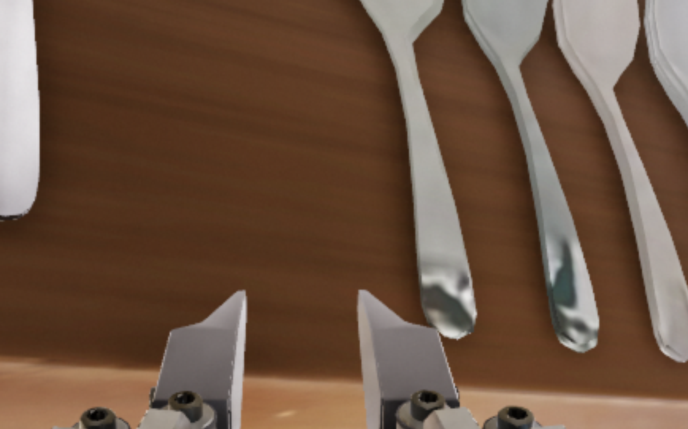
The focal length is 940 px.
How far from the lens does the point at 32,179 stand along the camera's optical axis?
0.239 metres

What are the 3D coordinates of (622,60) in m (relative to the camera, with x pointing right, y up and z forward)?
(0.118, 0.066, 0.412)

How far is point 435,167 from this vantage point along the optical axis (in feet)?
1.033

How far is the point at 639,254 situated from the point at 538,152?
54mm

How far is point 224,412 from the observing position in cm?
15.0

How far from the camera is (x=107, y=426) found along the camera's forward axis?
135mm

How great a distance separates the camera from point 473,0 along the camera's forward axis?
0.380 m

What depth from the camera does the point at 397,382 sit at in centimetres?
15.6

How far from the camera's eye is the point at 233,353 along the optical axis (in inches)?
6.47

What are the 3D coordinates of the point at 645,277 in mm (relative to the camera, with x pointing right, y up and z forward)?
(109, -23, 346)

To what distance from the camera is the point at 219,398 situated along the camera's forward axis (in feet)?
0.492

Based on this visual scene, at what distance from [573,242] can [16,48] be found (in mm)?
193

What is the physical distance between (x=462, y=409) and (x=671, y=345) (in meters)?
0.222

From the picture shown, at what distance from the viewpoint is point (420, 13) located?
359 mm

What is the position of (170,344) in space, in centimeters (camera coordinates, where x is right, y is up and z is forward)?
(-3.1, -2.3, 16.7)
